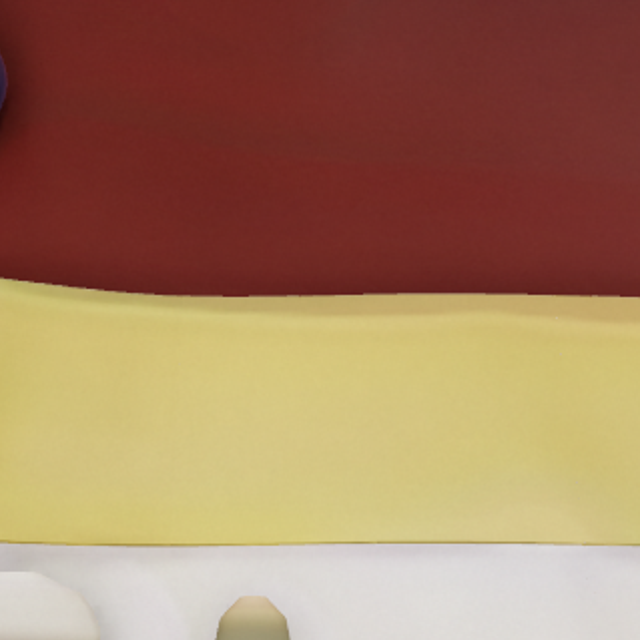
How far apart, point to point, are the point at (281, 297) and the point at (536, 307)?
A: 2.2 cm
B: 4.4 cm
B
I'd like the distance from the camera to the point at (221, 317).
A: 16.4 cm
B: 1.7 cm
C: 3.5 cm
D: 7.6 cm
A
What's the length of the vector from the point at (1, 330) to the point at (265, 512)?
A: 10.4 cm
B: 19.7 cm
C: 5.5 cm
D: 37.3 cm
C
